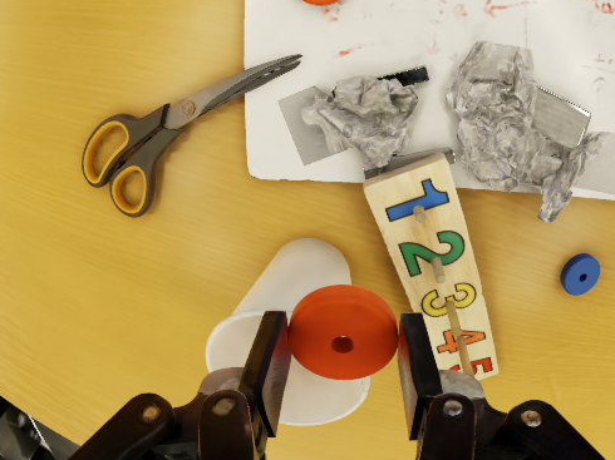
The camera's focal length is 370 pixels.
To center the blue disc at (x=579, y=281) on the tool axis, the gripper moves 191 millimeters to the right and 65 millimeters down.
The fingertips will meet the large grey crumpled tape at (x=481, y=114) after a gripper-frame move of 84 millimeters to the right, 62 millimeters up and 126 millimeters forward.
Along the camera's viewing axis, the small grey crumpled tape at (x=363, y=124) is 211 millimeters out.
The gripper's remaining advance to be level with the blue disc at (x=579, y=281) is 126 millimeters.
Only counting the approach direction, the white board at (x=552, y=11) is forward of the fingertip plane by 126 millimeters.
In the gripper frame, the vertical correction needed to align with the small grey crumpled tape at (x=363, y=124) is 54 millimeters up.
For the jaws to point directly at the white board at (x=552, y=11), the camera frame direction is up.
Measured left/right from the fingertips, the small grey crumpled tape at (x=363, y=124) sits 9 millimeters to the right.
